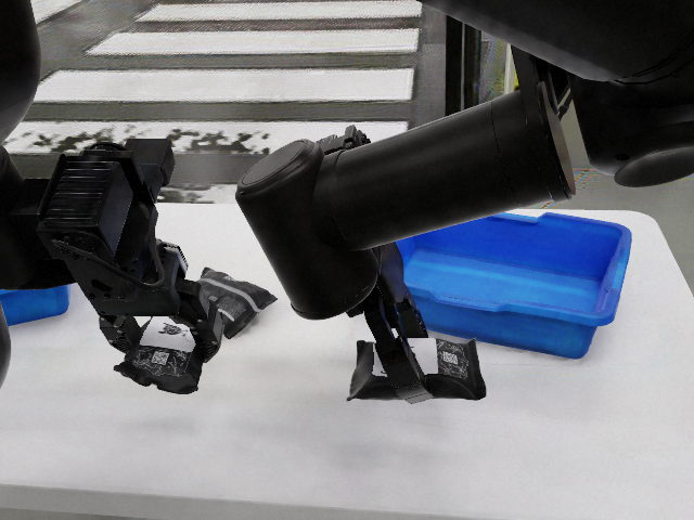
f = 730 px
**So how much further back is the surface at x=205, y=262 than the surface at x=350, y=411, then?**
286 millimetres.

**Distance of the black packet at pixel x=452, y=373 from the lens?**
709 millimetres.

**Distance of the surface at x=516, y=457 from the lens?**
732 millimetres.

